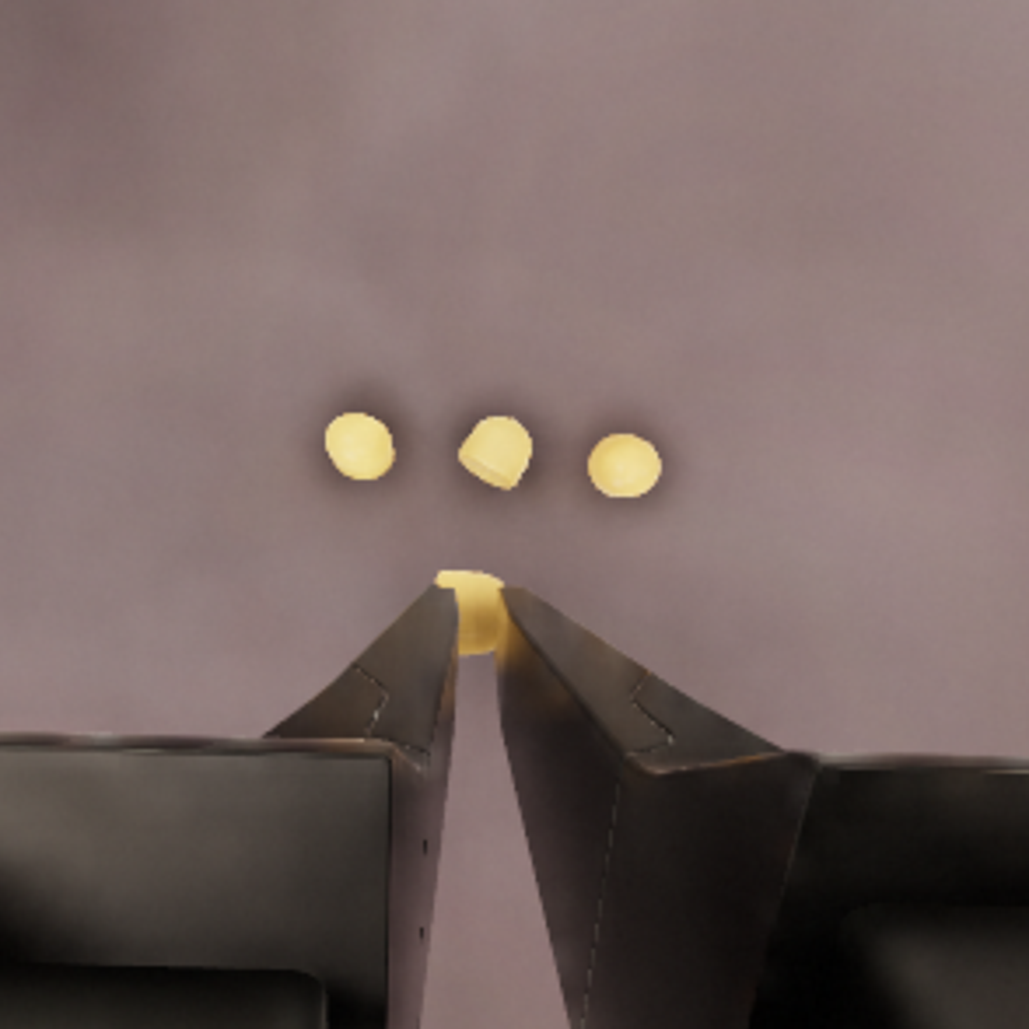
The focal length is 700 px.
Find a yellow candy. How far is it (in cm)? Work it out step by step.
Position in the image: (470, 642)
Endpoints: (469, 571), (469, 654)
Apparent size = 654 - 571 = 83 px
Physical size ≈ 1.2 cm
Distance from the camera = focal length × physical size / apparent size = 700 × 1.2 / 83 = 10.1 cm
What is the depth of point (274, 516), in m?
0.150
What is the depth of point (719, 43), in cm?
14.4
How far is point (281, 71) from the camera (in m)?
0.146
